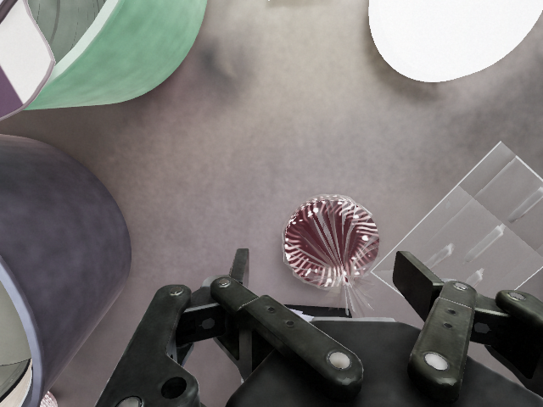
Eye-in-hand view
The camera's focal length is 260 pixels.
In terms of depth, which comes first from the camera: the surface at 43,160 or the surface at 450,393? the surface at 450,393
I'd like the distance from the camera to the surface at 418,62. roughly 36.3 centimetres
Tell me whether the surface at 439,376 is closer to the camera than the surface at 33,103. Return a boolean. true
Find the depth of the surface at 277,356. roughly 7.6 centimetres
